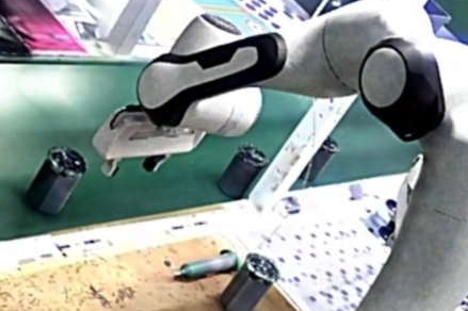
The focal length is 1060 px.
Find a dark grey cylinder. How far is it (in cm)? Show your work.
Location: (60, 172)
Edges: (39, 212), (73, 150)
Size in the image = √((73 - 39)² + (212 - 150)²) = 71 px
Physical size ≈ 11.3 cm
Distance from the camera = focal length · physical size / size in the image = 1060 · 11.3 / 71 = 168.7 cm
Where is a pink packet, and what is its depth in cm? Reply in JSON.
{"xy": [26, 15], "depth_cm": 208.0}
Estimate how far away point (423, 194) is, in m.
1.210
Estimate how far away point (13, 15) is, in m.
2.055
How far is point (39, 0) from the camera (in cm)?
216.4
